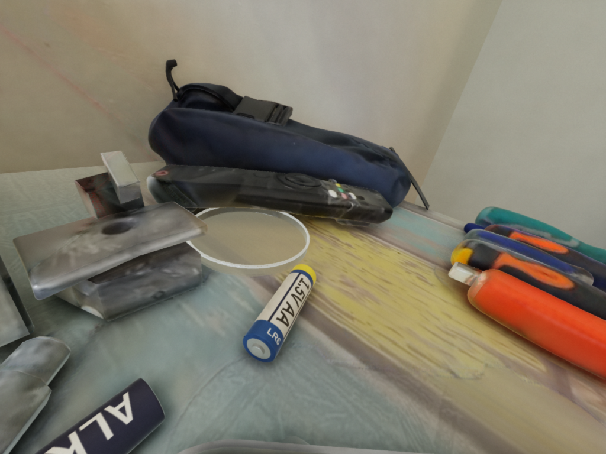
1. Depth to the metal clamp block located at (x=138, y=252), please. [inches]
It's about 3 inches away.
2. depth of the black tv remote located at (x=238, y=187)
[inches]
Estimated at 6 inches.
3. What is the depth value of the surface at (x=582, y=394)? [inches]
It's about 4 inches away.
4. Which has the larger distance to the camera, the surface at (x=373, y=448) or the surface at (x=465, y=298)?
The surface at (x=465, y=298), it's more distant.
